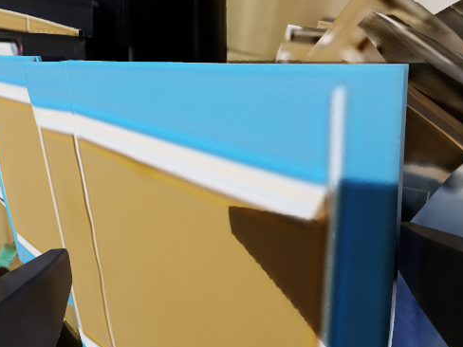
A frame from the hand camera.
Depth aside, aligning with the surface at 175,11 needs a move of 0.02 metres left and 0.08 metres up.
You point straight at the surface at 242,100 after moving 0.00 metres right and 0.04 metres up.
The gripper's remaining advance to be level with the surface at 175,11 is 0.24 metres.
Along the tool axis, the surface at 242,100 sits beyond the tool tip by 0.02 metres.
